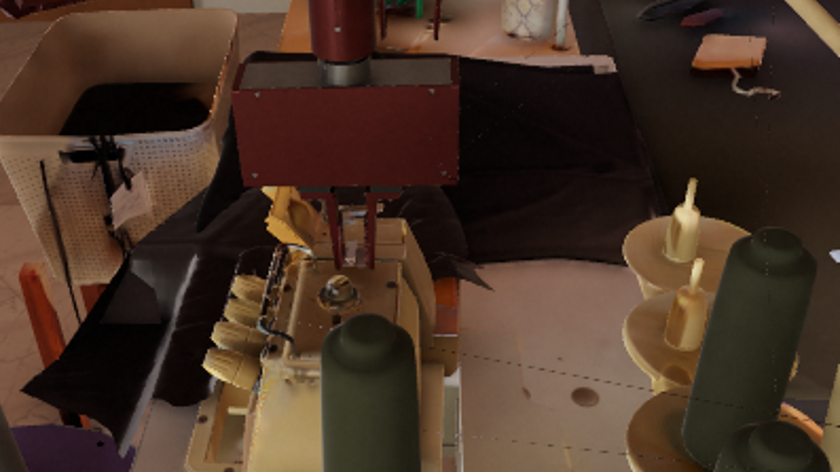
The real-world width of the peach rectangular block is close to 9.8cm.
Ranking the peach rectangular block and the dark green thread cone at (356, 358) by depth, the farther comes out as the peach rectangular block.
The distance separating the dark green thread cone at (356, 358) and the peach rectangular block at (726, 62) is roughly 124.5cm.
